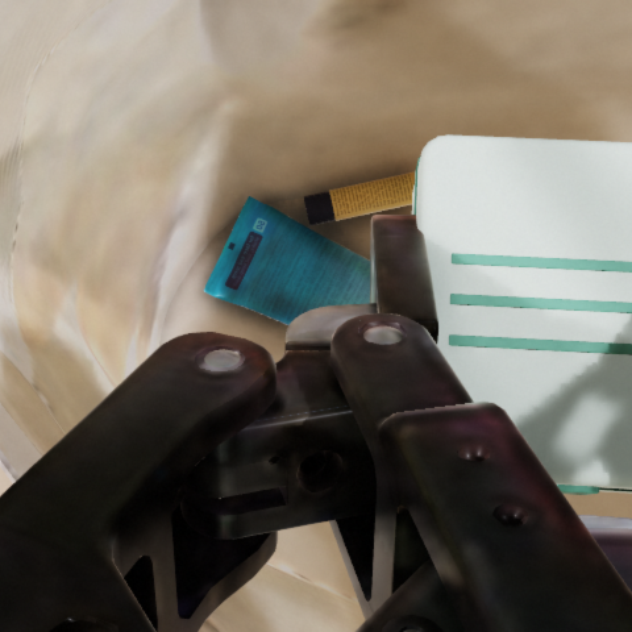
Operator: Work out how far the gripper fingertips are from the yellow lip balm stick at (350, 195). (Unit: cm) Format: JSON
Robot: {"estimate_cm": 36.5}
